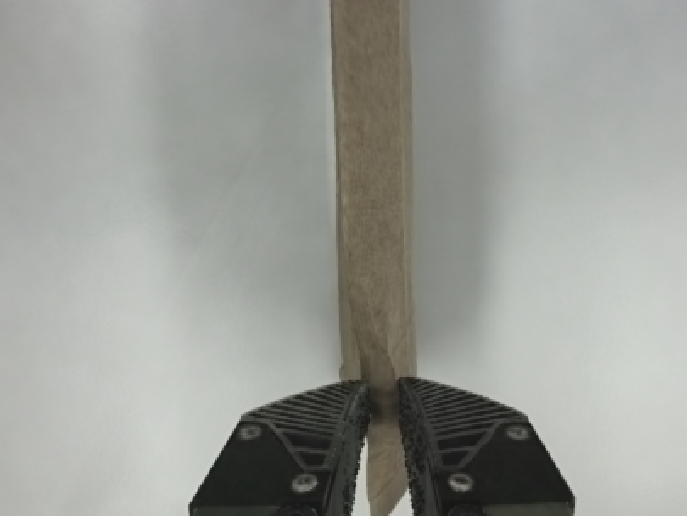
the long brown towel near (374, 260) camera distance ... 18 cm
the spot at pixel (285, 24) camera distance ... 31 cm
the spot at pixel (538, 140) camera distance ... 30 cm
